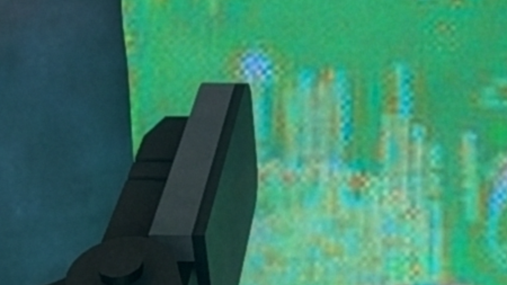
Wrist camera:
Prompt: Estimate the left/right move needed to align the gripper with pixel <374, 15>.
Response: left by 5 mm

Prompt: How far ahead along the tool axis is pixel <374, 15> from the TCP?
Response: approx. 40 mm

